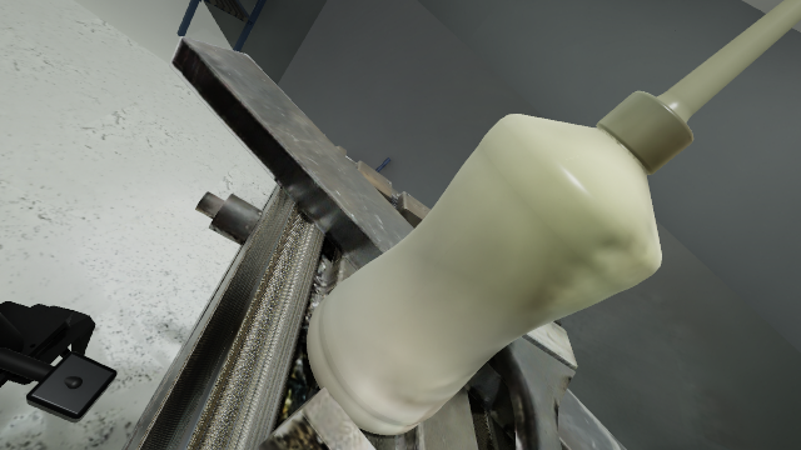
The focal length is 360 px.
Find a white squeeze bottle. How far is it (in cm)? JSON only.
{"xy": [535, 210], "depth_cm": 11.4}
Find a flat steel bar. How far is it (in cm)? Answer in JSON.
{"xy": [285, 144], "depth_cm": 25.2}
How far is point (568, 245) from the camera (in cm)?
11.3
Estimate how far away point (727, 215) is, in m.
1.27
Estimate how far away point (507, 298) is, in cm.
12.9
